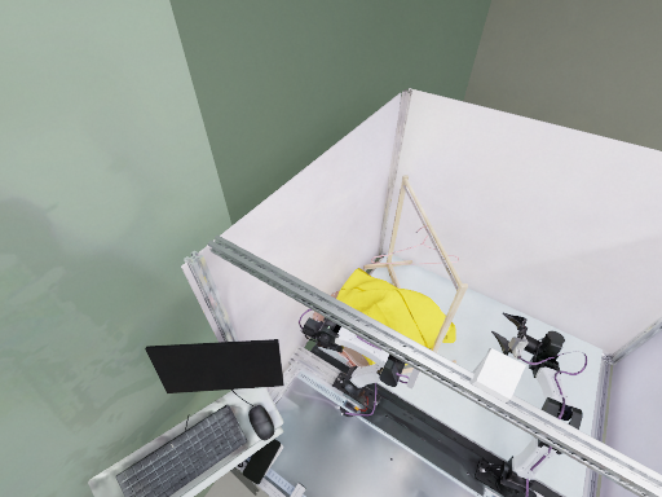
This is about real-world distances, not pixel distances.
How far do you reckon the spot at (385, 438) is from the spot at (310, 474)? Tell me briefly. Best guess: 0.31 metres.
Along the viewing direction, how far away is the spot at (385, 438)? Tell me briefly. 1.37 metres or so.
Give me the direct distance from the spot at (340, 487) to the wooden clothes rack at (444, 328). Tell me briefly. ~0.68 metres
